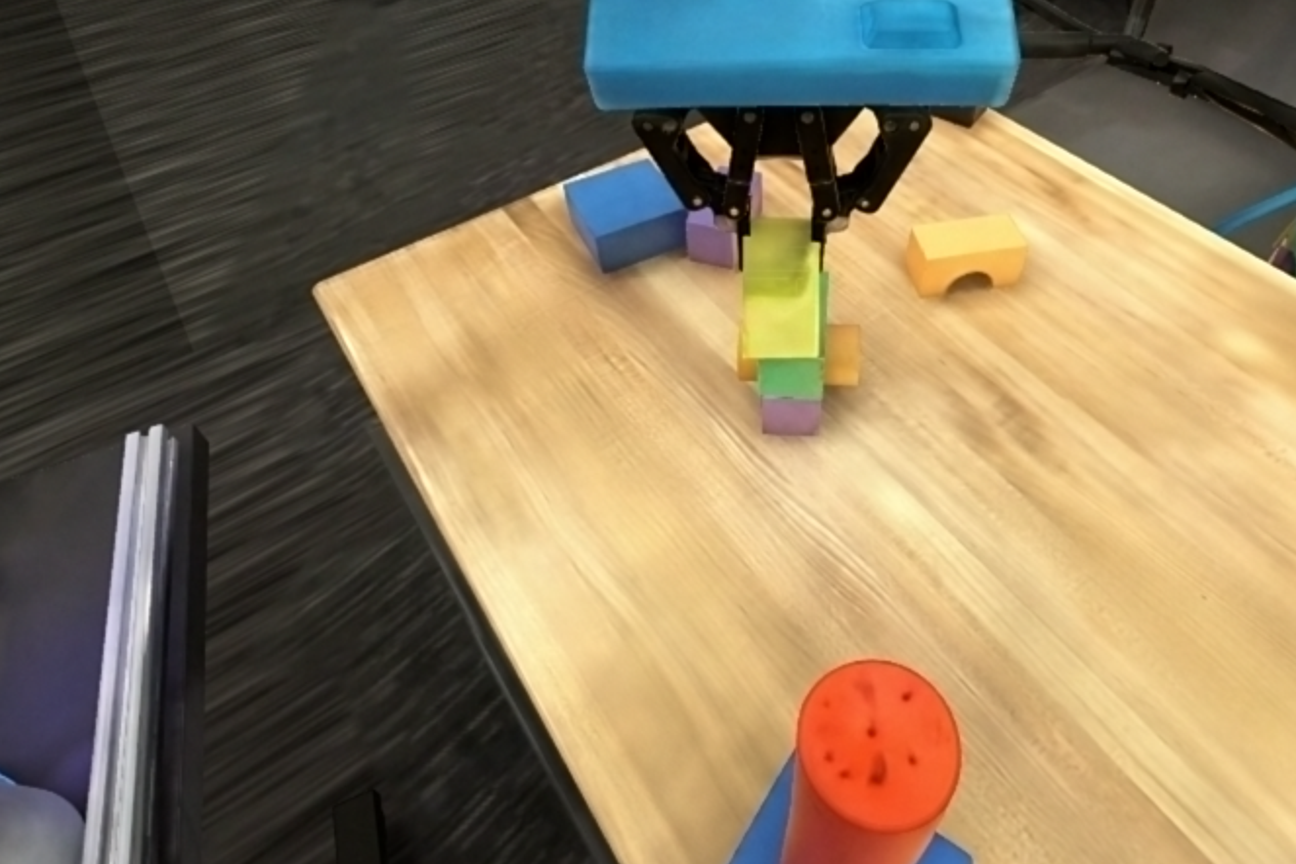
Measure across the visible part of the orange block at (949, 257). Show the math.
Physical size ≈ 8.8 cm
Edge pixels: (905, 263), (1027, 247)
Size in the image = √((1027 − 905)² + (263 − 247)²) = 123 px
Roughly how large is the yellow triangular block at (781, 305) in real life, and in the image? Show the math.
Physical size ≈ 7.2 cm
Edge pixels: (781, 217), (781, 357)
Size in the image = 357 − 217 = 140 px
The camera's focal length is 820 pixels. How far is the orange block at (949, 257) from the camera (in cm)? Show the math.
Depth = focal length × physical size / size in the image = 820 × 8.8 / 123 = 58.7 cm
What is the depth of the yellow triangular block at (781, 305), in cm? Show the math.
Depth = focal length × physical size / size in the image = 820 × 7.2 / 140 = 42.2 cm
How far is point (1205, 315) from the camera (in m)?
0.587
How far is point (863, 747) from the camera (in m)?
0.182
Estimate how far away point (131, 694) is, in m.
0.496
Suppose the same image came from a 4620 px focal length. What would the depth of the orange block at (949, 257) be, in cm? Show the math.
Depth = focal length × physical size / size in the image = 4620 × 8.8 / 123 = 330.5 cm
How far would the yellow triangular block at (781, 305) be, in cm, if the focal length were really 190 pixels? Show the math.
Depth = focal length × physical size / size in the image = 190 × 7.2 / 140 = 9.8 cm
